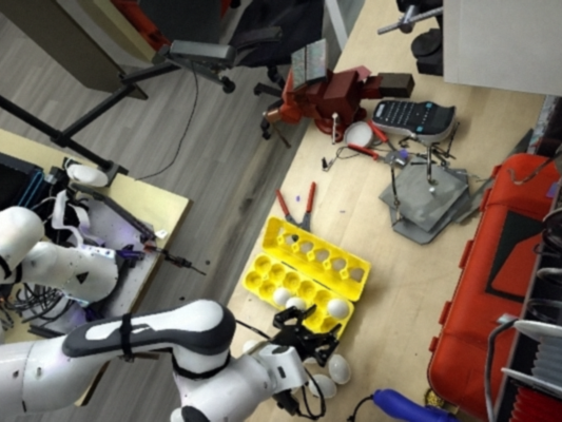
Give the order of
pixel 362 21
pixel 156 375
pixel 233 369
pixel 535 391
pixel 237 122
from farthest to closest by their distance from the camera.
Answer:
pixel 237 122, pixel 156 375, pixel 362 21, pixel 233 369, pixel 535 391

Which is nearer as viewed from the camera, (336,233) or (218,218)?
(336,233)

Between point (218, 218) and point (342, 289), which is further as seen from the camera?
point (218, 218)

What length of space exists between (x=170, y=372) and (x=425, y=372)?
5.306 ft

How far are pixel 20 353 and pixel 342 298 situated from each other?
0.617 m

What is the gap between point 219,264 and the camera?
7.213 ft

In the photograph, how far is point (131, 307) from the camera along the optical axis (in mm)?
1189

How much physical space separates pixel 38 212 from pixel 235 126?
133.8 centimetres

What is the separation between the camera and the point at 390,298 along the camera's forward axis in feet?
2.952

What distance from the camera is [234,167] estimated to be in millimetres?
2408

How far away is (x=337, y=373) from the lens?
84.1cm

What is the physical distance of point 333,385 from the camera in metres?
0.852

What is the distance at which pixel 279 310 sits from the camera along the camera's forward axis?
98.9cm

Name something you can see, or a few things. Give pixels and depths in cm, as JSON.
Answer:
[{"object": "black label maker", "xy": [392, 118], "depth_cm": 101.4}, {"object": "yellow egg tray", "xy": [266, 269], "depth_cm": 104.2}, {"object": "white jar lid", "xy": [356, 136], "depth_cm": 107.8}, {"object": "red bench vise", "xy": [320, 82], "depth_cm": 102.0}, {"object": "blue hot air gun", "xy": [385, 399], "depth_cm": 75.6}]

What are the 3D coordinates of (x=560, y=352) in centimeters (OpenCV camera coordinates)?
(27.1, 13.8, 36.9)

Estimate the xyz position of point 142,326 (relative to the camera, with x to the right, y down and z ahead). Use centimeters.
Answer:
(-21.7, 18.2, 62.4)

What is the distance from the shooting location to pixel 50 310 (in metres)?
1.248

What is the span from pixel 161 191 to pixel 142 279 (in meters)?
0.294
